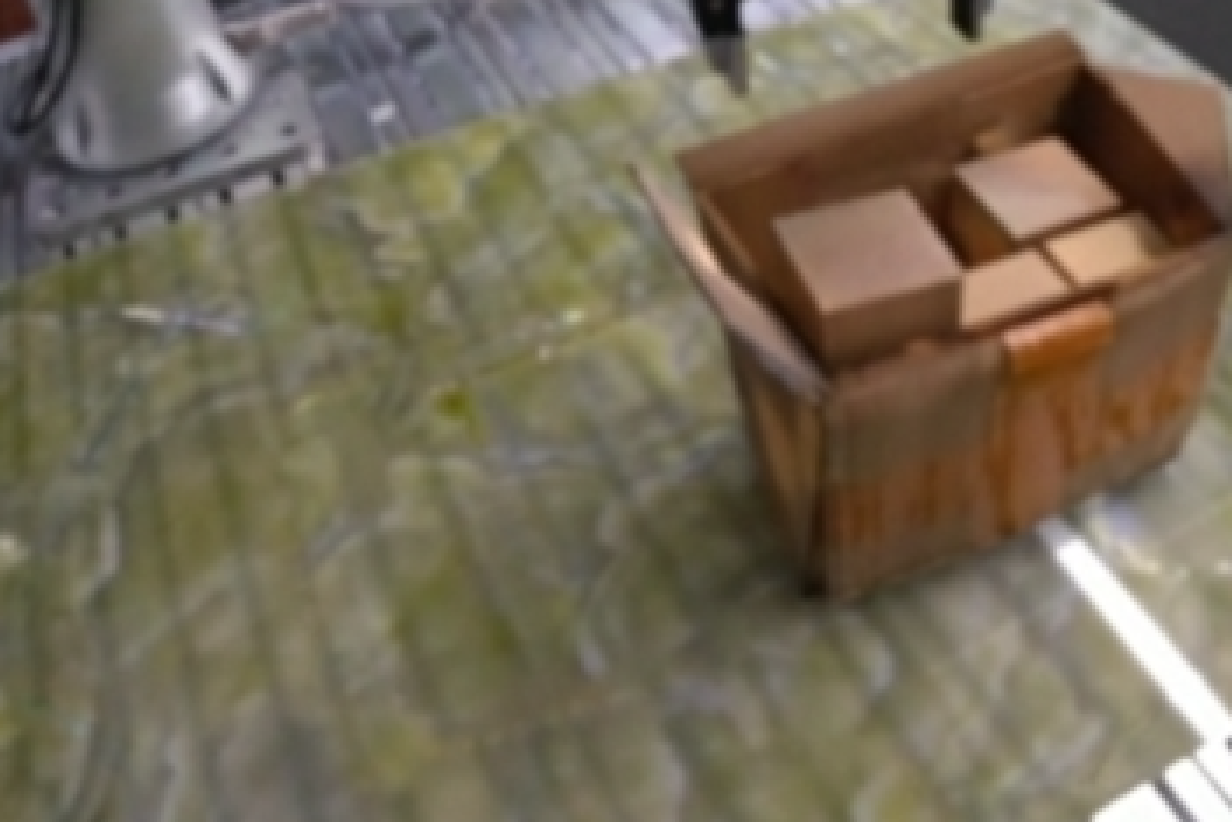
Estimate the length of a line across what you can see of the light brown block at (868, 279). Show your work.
Physical span ≈ 6.2 cm
Edges: (843, 203), (892, 349)
Span in the image = √((892 − 843)² + (349 − 203)²) = 154 px
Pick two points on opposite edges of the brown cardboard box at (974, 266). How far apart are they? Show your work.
Physical span ≈ 21.6 cm
Edges: (906, 77), (1063, 509)
Span in the image = √((1063 − 906)² + (509 − 77)²) = 460 px
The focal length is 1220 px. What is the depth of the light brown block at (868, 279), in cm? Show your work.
Distance from the camera = focal length × physical span / span in the image = 1220 × 6.2 / 154 = 49.1 cm
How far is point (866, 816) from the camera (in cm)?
45.2
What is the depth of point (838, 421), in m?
0.455
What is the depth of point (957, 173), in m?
0.575
